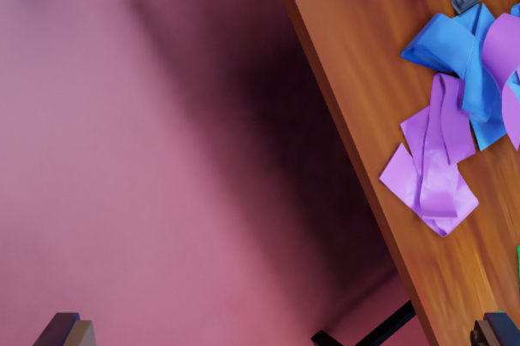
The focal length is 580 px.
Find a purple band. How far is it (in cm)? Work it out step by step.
Location: (440, 173)
Endpoints: (443, 219), (455, 77)
Apparent span = √((455 − 443)² + (219 − 77)²) = 143 px
Actual span ≈ 16.7 cm
Distance from the camera = focal length × actual span ÷ apparent span = 580 × 16.7 ÷ 143 = 67.7 cm
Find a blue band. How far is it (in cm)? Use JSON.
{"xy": [444, 55], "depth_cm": 65.0}
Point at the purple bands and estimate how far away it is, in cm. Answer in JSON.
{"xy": [406, 188], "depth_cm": 69.1}
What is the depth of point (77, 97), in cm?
118.9
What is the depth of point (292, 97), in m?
1.411
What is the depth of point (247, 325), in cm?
147.6
